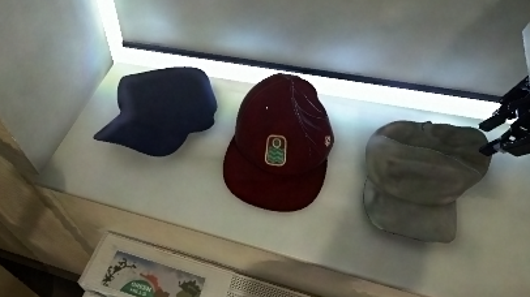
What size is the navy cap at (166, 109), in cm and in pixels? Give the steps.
Real size ≈ 19.7 cm
Endpoints: (117, 95), (214, 123)
Size in pixels = √((214 − 117)² + (123 − 95)²) = 101 px
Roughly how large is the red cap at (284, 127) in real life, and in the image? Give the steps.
Real size ≈ 26.1 cm
Endpoints: (264, 209), (297, 75)
Size in pixels = √((297 − 264)² + (209 − 75)²) = 138 px
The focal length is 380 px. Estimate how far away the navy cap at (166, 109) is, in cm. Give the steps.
Depth = focal length × real size ÷ size in pixels = 380 × 19.7 ÷ 101 = 74.1 cm
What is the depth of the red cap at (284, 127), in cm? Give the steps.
Depth = focal length × real size ÷ size in pixels = 380 × 26.1 ÷ 138 = 71.9 cm
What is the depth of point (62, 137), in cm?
76.4
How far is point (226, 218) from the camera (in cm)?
66.3
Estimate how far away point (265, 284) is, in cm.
77.0
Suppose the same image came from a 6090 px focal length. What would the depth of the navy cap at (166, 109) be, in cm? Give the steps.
Depth = focal length × real size ÷ size in pixels = 6090 × 19.7 ÷ 101 = 1187.9 cm
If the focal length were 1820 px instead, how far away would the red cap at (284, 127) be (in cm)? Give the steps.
Depth = focal length × real size ÷ size in pixels = 1820 × 26.1 ÷ 138 = 344.2 cm
